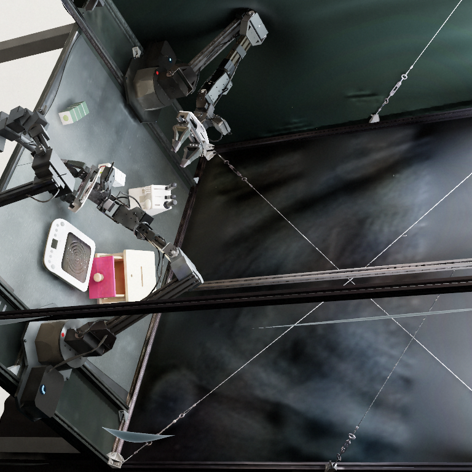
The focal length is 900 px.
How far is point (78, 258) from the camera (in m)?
2.441
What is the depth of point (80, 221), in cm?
252.1
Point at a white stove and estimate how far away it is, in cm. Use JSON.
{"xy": [67, 259], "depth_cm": 239.9}
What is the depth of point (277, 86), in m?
2.901
